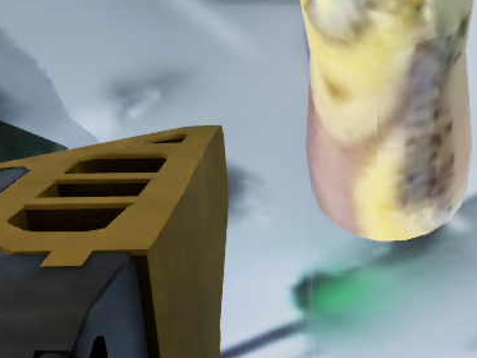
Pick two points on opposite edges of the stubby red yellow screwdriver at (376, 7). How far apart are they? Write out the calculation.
True span ≈ 2.7 cm
Edges: (302, 7), (473, 7)
Span in pixels = 473 - 302 = 171 px
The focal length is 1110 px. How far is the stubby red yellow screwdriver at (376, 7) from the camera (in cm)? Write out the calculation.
Distance from the camera = focal length · true span / span in pixels = 1110 · 2.7 / 171 = 17.5 cm
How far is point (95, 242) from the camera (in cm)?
10.0
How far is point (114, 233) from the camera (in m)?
0.10
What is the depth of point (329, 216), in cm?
20.0
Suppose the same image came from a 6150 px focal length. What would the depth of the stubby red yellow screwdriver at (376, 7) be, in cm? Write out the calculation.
Distance from the camera = focal length · true span / span in pixels = 6150 · 2.7 / 171 = 97.1 cm
